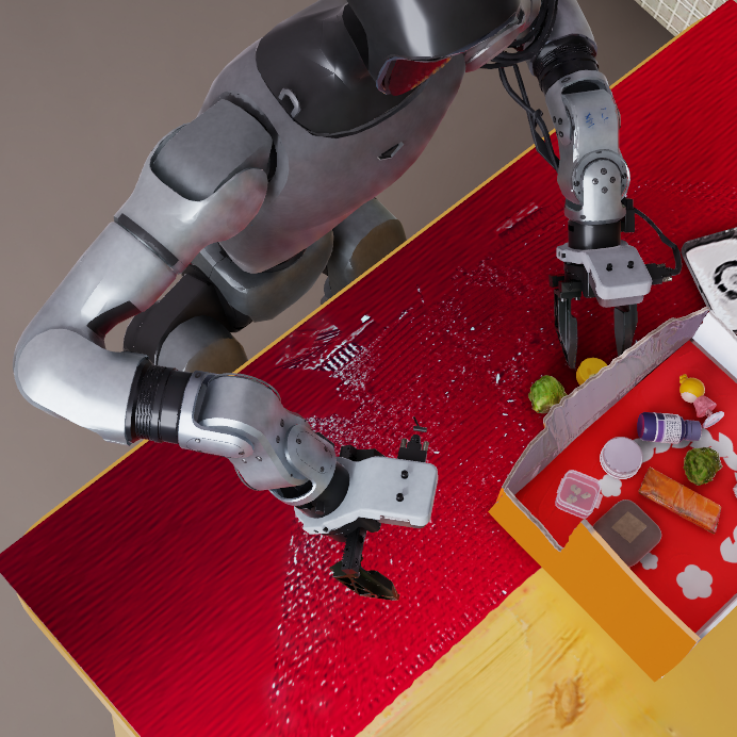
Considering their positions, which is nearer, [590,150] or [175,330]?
[590,150]

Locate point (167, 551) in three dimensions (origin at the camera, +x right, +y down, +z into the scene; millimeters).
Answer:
(-179, 162, 1382)

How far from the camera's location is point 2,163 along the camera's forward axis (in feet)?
7.972

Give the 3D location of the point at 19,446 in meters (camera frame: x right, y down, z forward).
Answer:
(-0.497, 0.112, 2.213)

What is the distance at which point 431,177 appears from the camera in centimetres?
249.7

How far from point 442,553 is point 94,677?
0.326m

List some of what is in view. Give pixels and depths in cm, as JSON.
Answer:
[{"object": "purple bottle", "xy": [670, 433], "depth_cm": 145.5}, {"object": "orange rectangular bar", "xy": [705, 517], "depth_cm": 143.7}, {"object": "pale round container", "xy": [619, 459], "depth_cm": 144.6}]

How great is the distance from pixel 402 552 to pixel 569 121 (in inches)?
16.48

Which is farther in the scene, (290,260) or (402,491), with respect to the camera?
(290,260)

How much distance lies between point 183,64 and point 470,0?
1561 mm

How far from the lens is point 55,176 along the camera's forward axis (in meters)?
2.429

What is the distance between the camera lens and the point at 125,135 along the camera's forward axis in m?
2.477

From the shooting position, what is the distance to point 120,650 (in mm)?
1337

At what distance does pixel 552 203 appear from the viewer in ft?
5.235

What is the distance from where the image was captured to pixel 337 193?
1259mm

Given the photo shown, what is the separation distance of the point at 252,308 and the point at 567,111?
0.367m

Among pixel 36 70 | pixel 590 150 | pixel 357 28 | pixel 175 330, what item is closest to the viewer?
pixel 357 28

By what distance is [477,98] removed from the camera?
258.0cm
